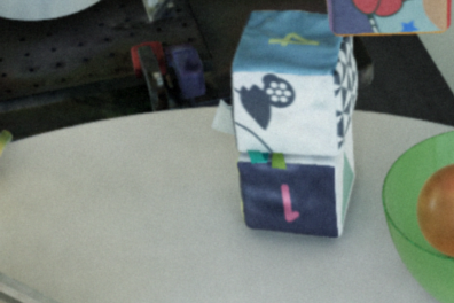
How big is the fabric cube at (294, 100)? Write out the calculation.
True size: about 10.9 cm
Edges: (292, 10), (296, 154)
Apparent size = sqrt((296 - 292)^2 + (154 - 10)^2) = 144 px
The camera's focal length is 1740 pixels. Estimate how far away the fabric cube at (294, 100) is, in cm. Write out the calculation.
Distance from the camera = focal length * true size / apparent size = 1740 * 10.9 / 144 = 131.7 cm
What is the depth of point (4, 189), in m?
1.41
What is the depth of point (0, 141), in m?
1.42
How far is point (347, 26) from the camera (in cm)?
115.2
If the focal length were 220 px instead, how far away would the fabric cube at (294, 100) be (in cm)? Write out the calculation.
Distance from the camera = focal length * true size / apparent size = 220 * 10.9 / 144 = 16.7 cm
